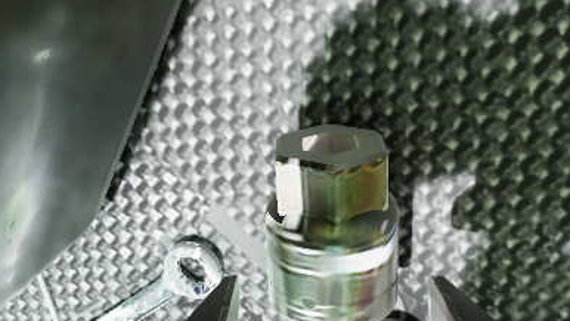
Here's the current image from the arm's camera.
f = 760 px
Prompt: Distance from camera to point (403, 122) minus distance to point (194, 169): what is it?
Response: -27 mm

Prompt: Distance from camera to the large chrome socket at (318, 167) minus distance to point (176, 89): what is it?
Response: -38 mm

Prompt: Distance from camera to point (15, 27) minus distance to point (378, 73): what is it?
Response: -60 mm

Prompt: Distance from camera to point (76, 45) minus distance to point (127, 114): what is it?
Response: -47 mm

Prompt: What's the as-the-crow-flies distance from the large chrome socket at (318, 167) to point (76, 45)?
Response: 52 mm

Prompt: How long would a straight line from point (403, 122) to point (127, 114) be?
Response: 64 mm

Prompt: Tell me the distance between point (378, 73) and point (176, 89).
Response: 53 mm

